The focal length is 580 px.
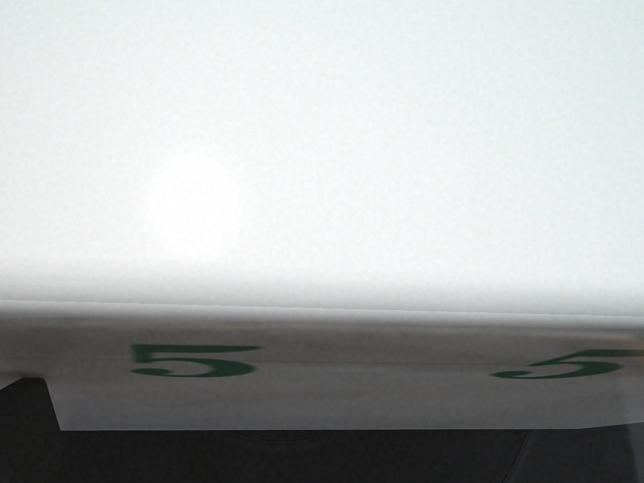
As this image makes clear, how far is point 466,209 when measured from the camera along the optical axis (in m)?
0.057

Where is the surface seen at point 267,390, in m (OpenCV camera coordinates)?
(-0.009, 0.025, 0.098)

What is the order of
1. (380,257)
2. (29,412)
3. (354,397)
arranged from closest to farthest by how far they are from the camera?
1. (380,257)
2. (29,412)
3. (354,397)

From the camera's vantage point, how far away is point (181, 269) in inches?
2.00

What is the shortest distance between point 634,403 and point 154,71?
4.83 inches

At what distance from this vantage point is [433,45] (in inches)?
2.53

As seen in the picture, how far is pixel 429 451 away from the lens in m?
0.252

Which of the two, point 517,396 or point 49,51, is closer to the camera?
point 49,51

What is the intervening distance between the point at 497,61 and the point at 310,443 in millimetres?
211

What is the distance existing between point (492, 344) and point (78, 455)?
0.219 meters

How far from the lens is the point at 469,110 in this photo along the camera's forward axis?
62mm

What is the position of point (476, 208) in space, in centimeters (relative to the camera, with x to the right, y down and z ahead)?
(1.5, -0.3, 5.7)

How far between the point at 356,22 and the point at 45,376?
0.204 ft

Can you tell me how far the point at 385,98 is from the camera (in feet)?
0.199

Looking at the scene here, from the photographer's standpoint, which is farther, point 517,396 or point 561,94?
point 517,396

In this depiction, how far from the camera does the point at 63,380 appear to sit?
8.4cm

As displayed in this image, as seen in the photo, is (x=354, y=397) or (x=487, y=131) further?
(x=354, y=397)

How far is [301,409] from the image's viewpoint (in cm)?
13.4

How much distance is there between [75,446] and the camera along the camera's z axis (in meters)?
0.233

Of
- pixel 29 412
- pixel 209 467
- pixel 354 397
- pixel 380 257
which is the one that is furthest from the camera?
pixel 209 467

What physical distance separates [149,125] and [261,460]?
0.212 m

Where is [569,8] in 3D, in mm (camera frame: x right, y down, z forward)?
(30, -28, 69)

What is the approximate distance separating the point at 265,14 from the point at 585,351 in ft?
0.171
